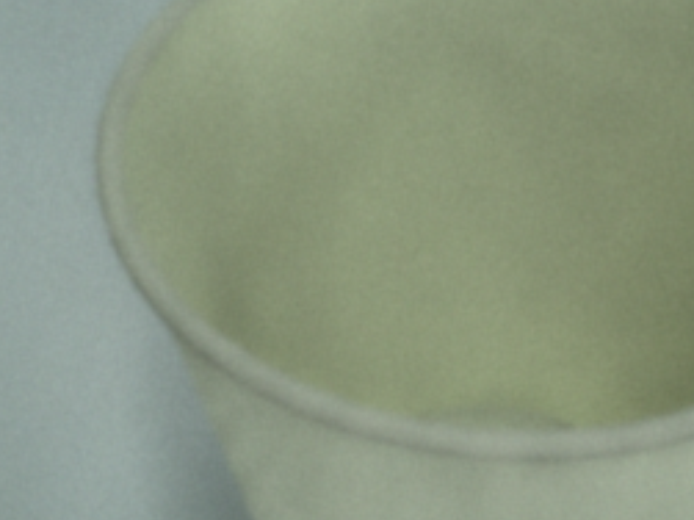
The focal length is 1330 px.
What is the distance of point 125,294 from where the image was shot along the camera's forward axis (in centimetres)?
22.0

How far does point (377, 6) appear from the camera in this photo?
0.150m

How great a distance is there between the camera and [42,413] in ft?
0.670

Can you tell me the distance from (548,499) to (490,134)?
0.069 meters

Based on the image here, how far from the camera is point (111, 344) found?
0.698 feet

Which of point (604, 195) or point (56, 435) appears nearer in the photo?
point (604, 195)

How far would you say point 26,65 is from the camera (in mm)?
262

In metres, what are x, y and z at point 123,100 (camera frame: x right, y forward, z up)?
(-0.020, 0.123, 0.014)

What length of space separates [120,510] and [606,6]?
9.8 centimetres

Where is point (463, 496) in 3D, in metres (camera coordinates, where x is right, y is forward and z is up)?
(0.009, 0.104, -0.019)

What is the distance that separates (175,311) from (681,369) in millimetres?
85

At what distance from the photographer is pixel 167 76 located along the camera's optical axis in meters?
0.132

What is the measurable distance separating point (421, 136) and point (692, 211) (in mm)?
34

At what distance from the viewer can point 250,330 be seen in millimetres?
157

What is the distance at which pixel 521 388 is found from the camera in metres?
0.190

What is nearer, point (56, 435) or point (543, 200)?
point (543, 200)
